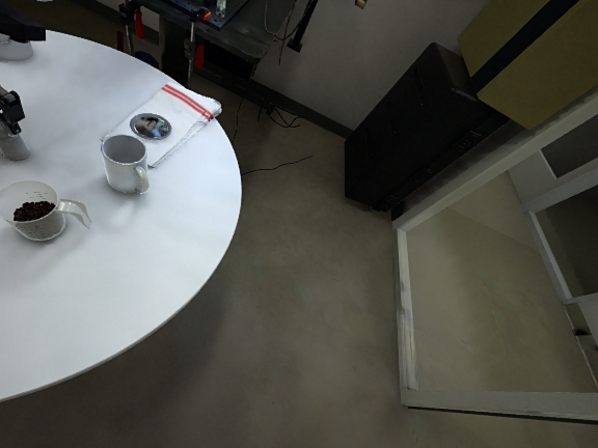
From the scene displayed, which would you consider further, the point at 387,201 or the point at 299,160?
the point at 299,160

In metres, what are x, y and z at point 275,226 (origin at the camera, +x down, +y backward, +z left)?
(0.018, -1.602, 0.154)

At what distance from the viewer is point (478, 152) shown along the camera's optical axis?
64.23 inches

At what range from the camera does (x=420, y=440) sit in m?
1.358

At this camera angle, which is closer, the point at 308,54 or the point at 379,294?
the point at 379,294

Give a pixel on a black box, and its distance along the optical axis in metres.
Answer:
[412, 155], 1.571 metres

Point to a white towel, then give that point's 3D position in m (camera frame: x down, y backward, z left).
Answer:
[167, 101], at (-0.348, -0.724, 0.378)

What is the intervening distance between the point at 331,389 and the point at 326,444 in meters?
0.206

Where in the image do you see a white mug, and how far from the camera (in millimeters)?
(118,166), 488 millimeters

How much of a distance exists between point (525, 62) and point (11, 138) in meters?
1.641

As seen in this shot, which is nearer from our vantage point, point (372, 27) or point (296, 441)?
point (296, 441)

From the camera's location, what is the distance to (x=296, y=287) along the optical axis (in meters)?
1.461

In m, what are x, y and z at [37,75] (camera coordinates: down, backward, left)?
(-0.370, -0.599, 0.652)

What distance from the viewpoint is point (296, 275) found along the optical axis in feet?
4.921

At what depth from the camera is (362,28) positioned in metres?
1.753

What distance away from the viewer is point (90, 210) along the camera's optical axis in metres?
0.508

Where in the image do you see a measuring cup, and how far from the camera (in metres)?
[33,231], 0.406 metres

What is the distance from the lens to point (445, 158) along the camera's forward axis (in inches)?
61.39

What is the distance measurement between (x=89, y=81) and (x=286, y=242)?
114.5 centimetres

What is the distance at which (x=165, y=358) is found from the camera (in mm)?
1034

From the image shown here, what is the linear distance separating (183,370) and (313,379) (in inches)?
23.25
